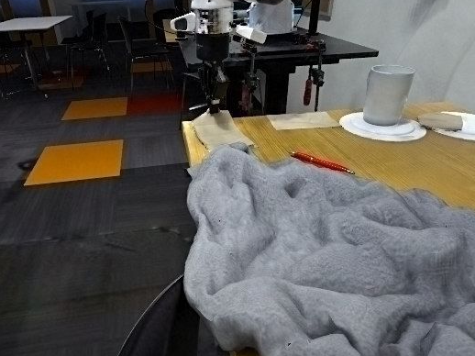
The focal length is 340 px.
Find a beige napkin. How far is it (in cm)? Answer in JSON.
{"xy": [294, 124], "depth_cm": 83.7}
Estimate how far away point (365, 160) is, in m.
0.666
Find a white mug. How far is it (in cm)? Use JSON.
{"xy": [384, 83], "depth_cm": 73.4}
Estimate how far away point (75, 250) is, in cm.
162.3
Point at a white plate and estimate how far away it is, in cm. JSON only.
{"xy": [470, 128], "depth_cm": 75.5}
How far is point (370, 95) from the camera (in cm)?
77.0
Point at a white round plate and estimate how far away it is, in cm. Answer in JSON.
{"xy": [350, 123], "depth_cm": 82.3}
